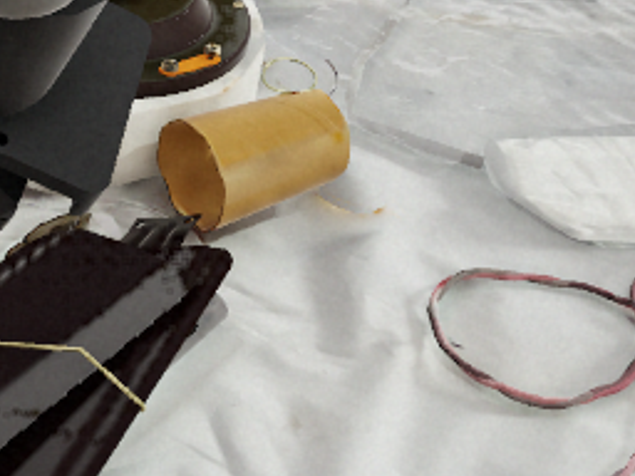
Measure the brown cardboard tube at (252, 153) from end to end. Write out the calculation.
True size ≈ 11.8 cm
Opposite edges: (166, 184), (344, 121)
Size in the image = √((344 − 166)² + (184 − 121)²) = 189 px
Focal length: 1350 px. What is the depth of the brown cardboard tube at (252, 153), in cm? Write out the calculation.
Distance = focal length × true size ÷ size in the image = 1350 × 11.8 ÷ 189 = 84.3 cm
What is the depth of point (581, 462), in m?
0.690
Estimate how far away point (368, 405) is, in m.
0.708
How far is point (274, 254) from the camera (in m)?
0.810
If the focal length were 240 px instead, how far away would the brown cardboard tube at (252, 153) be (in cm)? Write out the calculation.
Distance = focal length × true size ÷ size in the image = 240 × 11.8 ÷ 189 = 15.0 cm
